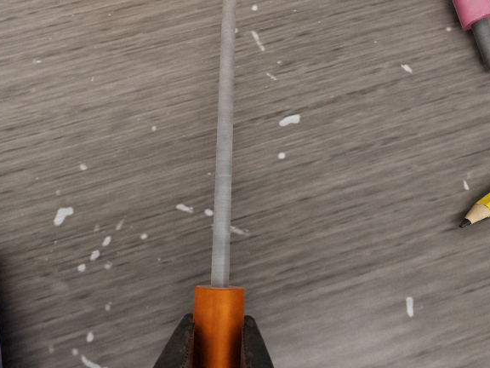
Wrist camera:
1. How far ahead of the fingertips is the pin, measured along the gripper's pointing direction?
Roughly 141 mm
2. Tell me if the pin is further right than the fingers.
Yes
3. Up-down offset from the TCP line to the pin, per the wrist camera?
104 mm up
